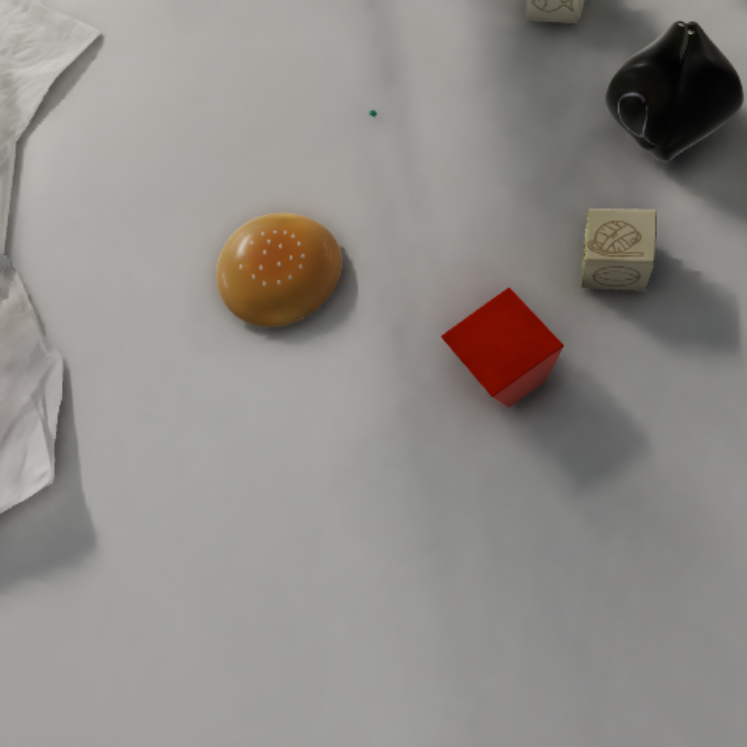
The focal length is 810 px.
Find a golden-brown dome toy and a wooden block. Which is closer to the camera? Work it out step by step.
Golden-brown dome toy: at (252, 287), depth ~ 44.6 cm
Wooden block: at (612, 241), depth ~ 38.8 cm
Depths: 38.8 < 44.6
Closer to the camera: wooden block
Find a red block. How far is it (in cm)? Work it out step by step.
Position in the image: (520, 350)
Edges: (476, 310), (539, 385)
Size in the image = sqrt((539 - 476)**2 + (385 - 310)**2) = 98 px
Real size ~ 4.9 cm
Distance from the camera = focal length * real size / size in the image = 810 * 4.9 / 98 = 40.5 cm
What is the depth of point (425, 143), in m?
0.473
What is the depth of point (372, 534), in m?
0.397
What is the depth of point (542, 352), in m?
0.375
